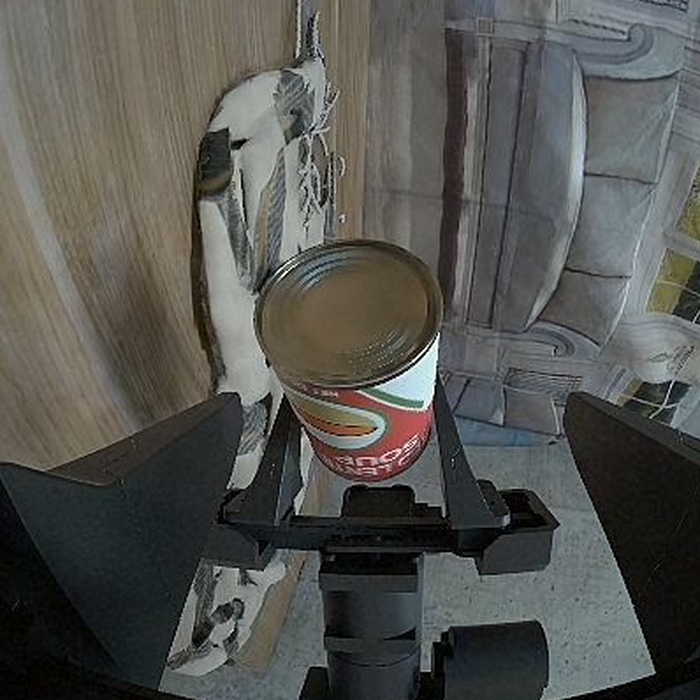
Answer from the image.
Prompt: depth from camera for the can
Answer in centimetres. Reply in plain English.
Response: Looks like 14.9 cm.

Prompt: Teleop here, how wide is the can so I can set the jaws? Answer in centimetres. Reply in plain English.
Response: Somewhere near 6.2 cm.

